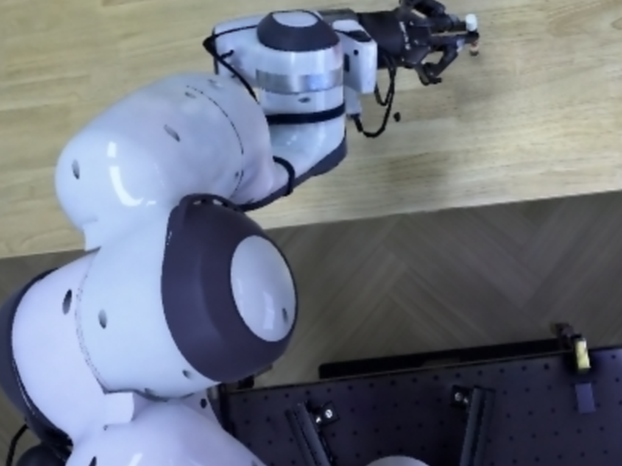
Which lies at a shorter distance from the camera: the point at (477, 130) or the point at (109, 348)?
Answer:
The point at (109, 348) is the nearer one.
how far away is the point at (346, 345) from the camera in this shot
Answer:
I'd say 178.6 cm.
Is the point at (388, 197) less than 80 cm away from where the picture was taken? (yes/no)
Answer:
no
Which one is farther, camera-wise: the point at (240, 242) or the point at (301, 374)?
Answer:
It would be the point at (301, 374).
Please compute the straight-line distance between the point at (388, 197) and the point at (563, 130).
Answer:
It comes to 28.1 cm.
Estimate the true distance between the point at (240, 242) and the point at (109, 348).
Answer:
Estimated: 9.9 cm.
